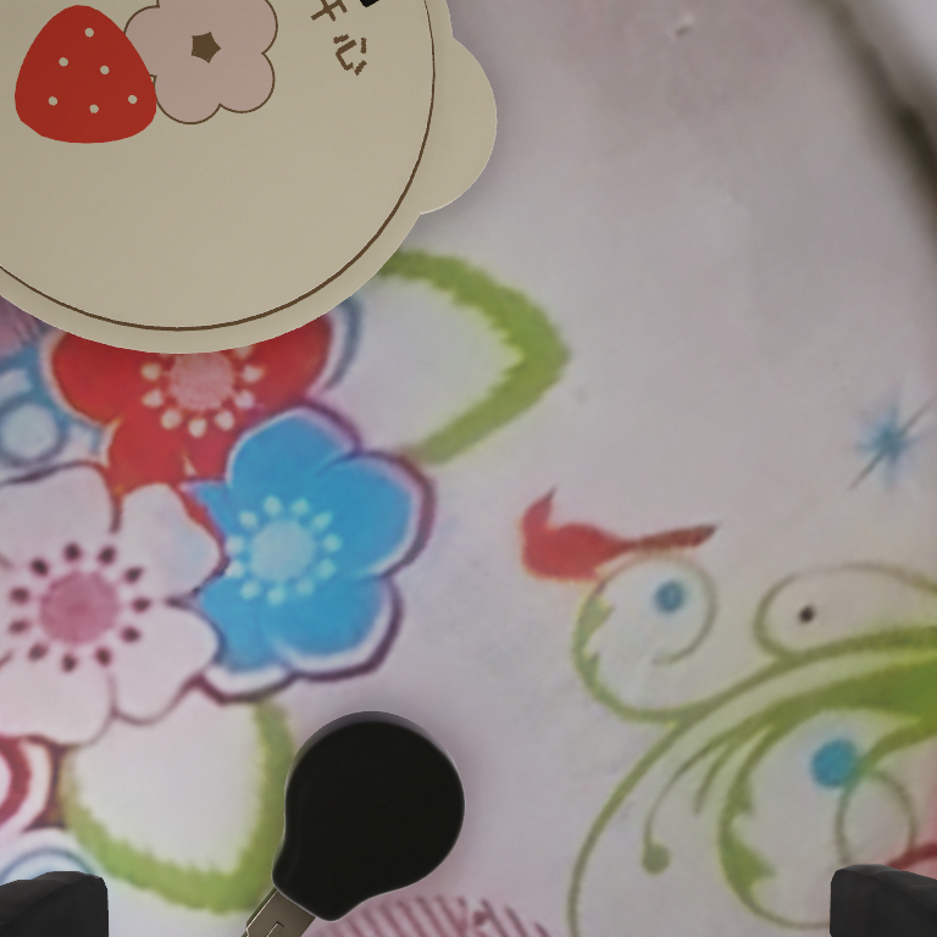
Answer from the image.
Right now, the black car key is 5.0 centimetres from the gripper tips.
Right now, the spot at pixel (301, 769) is 5.2 centimetres from the gripper tips.
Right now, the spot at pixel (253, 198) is 9.9 centimetres from the gripper tips.
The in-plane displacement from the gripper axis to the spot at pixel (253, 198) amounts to 2.7 centimetres left and 8.4 centimetres up.
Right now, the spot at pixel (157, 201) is 10.2 centimetres from the gripper tips.
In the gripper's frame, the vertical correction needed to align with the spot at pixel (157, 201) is 8.4 centimetres up.
